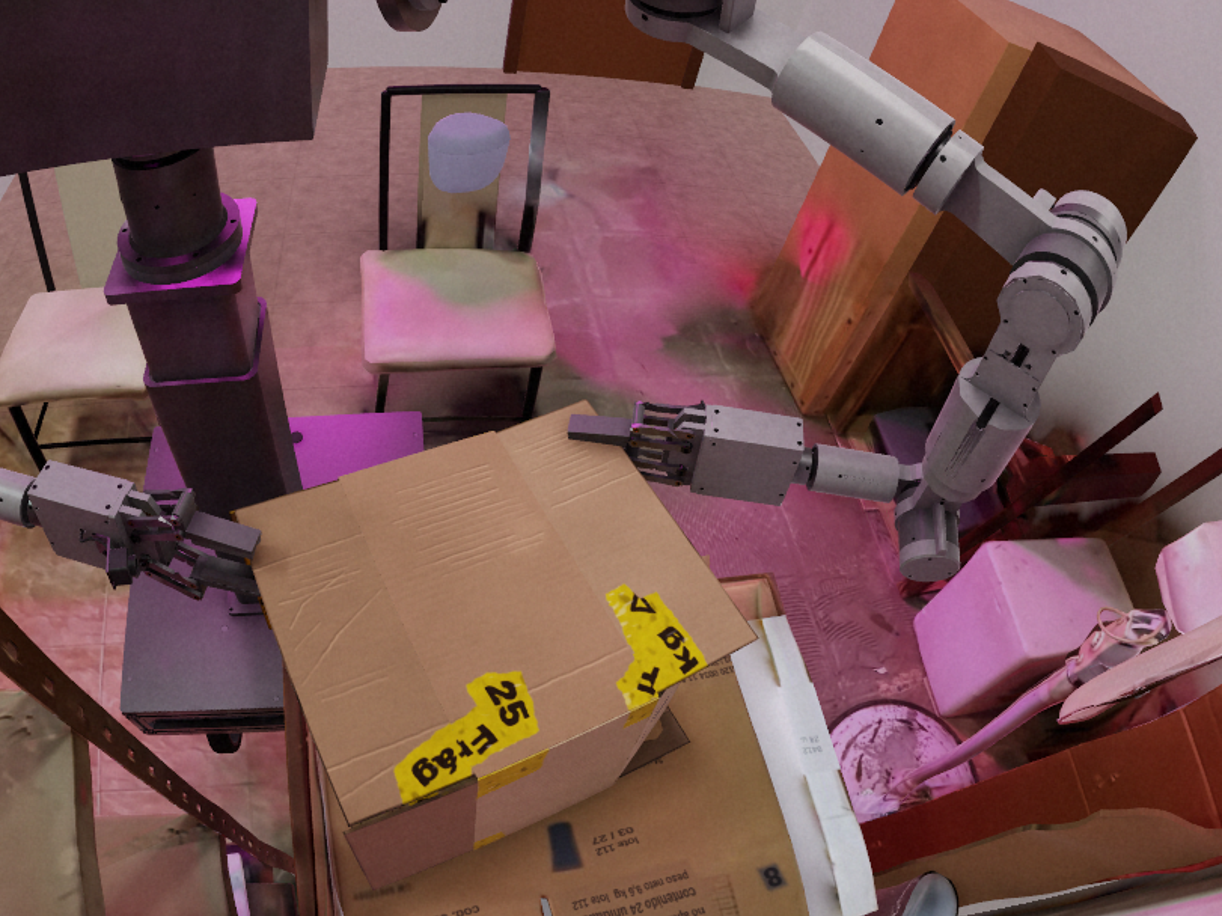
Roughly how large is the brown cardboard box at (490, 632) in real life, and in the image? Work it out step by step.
True size ≈ 35.3 cm
Endpoints: (298, 702), (700, 556)
Size in pixels = √((700 − 298)² + (702 − 556)²) = 428 px
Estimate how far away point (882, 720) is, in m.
1.803
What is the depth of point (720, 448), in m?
0.699
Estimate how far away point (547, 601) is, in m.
0.633
